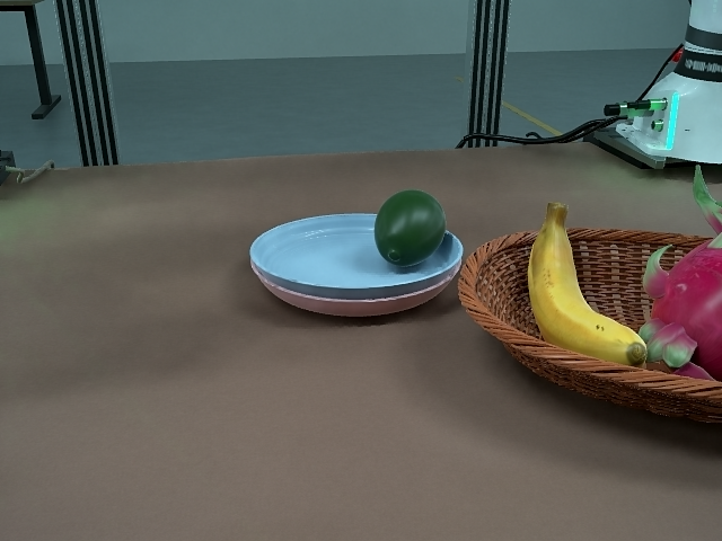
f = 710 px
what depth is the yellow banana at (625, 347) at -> I'd say 44 cm.
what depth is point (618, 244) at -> I'd say 63 cm.
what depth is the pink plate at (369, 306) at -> I'd say 60 cm.
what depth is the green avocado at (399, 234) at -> I'd say 65 cm.
